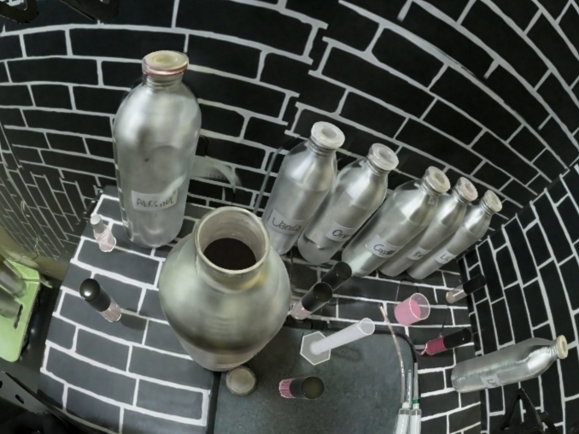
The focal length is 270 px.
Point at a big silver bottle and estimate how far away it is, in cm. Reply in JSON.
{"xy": [139, 136], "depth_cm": 20.2}
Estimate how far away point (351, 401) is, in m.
0.317
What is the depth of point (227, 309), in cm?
14.2
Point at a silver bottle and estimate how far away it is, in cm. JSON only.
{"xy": [394, 225], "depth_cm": 31.8}
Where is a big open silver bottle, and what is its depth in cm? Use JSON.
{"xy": [223, 306], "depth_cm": 14.2}
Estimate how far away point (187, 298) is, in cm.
14.2
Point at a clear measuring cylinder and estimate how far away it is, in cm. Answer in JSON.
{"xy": [316, 343], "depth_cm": 32.8}
